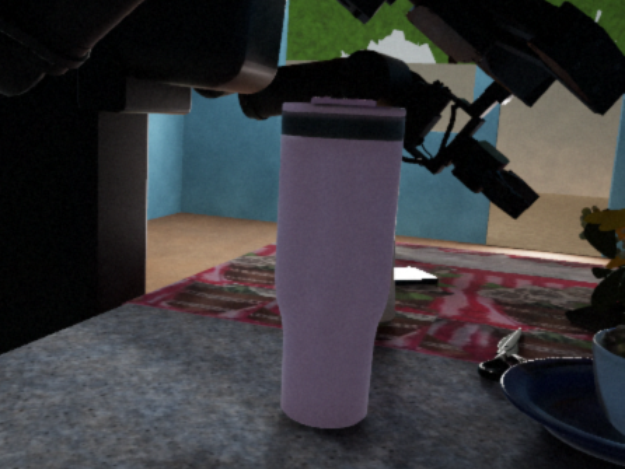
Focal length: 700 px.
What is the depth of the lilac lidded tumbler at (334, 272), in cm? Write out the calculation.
True span: about 23.0 cm
Opposite edges: (327, 428), (343, 113)
Apparent span = sqrt((343 - 327)^2 + (428 - 113)^2) = 315 px
Depth = focal length * true span / apparent span = 700 * 23.0 / 315 = 51.1 cm
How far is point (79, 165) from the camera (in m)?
0.822
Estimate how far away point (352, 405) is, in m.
0.527
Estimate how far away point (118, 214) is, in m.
0.886
